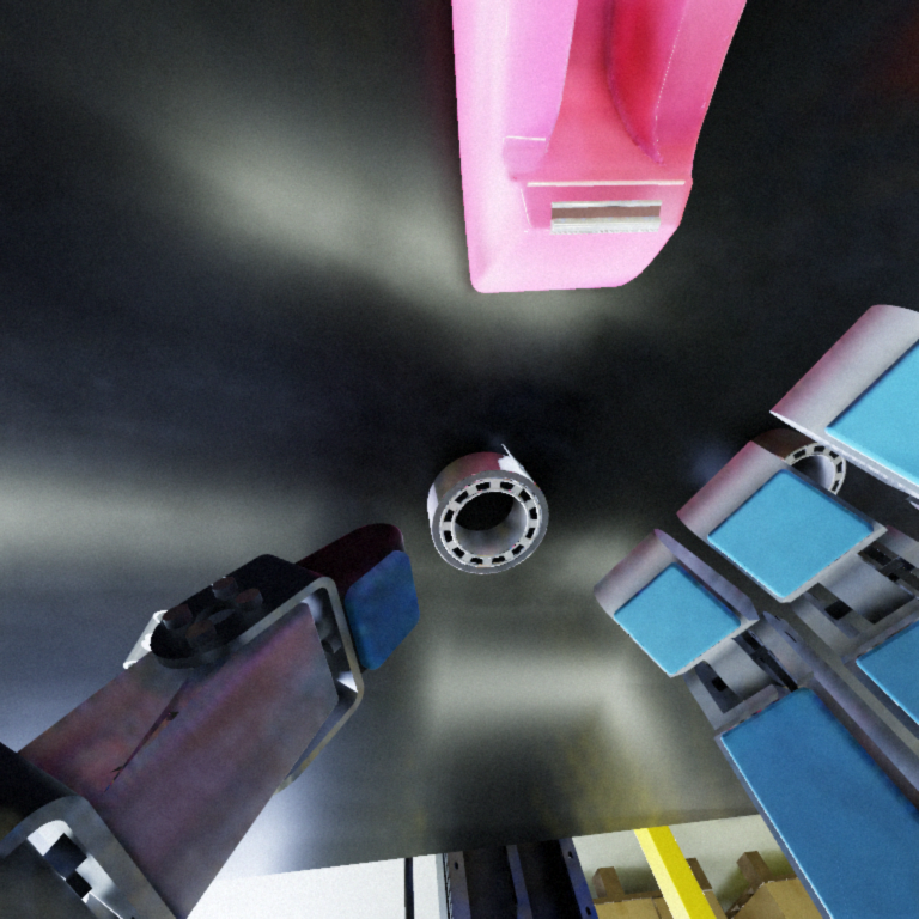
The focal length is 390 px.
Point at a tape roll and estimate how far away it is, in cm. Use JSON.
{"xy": [479, 480], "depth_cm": 12.4}
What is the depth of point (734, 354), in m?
0.14
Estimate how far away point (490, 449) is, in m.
0.14
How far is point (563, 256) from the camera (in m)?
0.10
